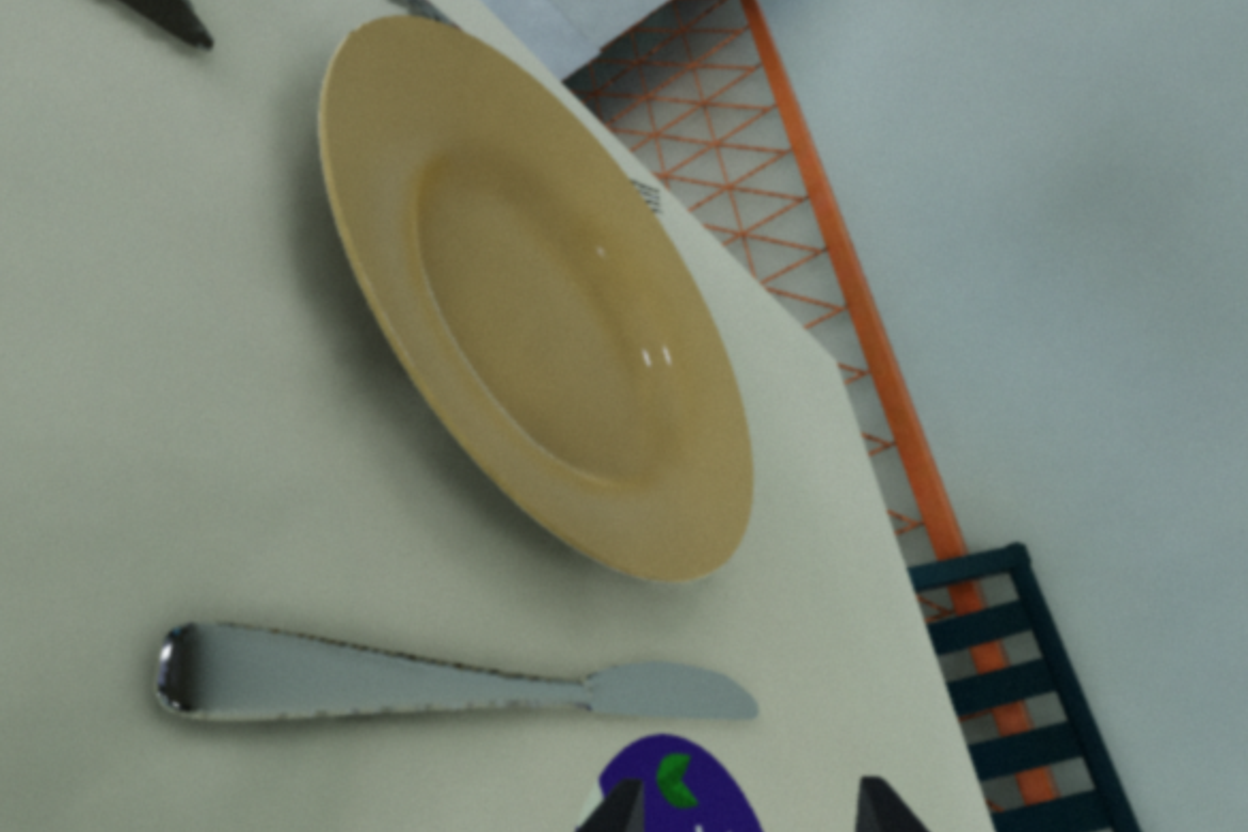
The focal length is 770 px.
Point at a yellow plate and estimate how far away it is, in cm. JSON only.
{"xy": [626, 353], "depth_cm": 35.1}
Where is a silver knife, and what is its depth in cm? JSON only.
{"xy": [186, 664], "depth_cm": 14.0}
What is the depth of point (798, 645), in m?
0.388
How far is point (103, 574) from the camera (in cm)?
14.0
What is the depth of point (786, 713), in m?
0.345
